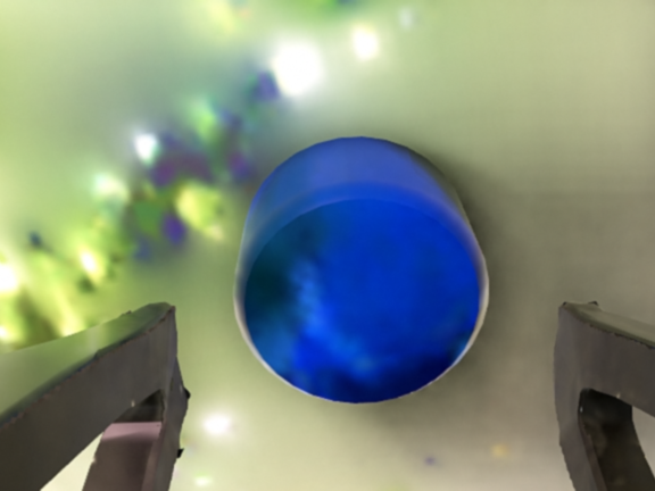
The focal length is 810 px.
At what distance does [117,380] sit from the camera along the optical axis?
3.28 inches

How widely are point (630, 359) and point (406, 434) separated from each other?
0.223ft

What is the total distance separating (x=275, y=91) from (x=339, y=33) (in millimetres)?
13

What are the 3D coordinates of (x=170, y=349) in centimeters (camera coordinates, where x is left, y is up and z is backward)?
(2.1, -1.4, -10.7)

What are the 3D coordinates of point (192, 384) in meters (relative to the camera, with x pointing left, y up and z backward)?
(0.024, -0.025, -0.145)

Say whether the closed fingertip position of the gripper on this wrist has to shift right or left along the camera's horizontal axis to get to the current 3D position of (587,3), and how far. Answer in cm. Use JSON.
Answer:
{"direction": "right", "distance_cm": 3.2}

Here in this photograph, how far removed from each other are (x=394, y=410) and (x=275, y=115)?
0.195ft

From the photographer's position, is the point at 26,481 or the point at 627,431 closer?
the point at 26,481

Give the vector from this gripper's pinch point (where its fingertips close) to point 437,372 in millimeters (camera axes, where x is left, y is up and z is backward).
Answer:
(-11, -4, -3)

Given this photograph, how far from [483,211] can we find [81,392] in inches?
3.08

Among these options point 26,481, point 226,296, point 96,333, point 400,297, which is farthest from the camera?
point 226,296

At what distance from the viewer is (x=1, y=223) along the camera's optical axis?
0.13 m

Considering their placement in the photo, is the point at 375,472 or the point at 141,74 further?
the point at 375,472

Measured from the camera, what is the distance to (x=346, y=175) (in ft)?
0.36

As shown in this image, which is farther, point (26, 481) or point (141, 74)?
point (141, 74)

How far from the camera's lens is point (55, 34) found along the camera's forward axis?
11.8 cm

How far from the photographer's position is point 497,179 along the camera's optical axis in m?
0.13

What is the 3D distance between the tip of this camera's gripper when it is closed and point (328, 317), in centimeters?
0.7

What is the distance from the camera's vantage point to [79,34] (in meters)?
0.12

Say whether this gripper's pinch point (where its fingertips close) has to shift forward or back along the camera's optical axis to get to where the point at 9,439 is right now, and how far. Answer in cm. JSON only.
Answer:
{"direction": "back", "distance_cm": 6.0}

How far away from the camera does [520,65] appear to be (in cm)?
12.1

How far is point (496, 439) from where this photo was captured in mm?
151

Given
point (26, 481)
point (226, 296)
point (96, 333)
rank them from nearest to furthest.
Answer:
1. point (26, 481)
2. point (96, 333)
3. point (226, 296)

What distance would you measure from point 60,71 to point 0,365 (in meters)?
0.06

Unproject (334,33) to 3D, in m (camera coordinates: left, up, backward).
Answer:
(-0.001, 0.031, -0.119)

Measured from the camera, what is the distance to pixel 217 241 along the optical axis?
5.24 inches
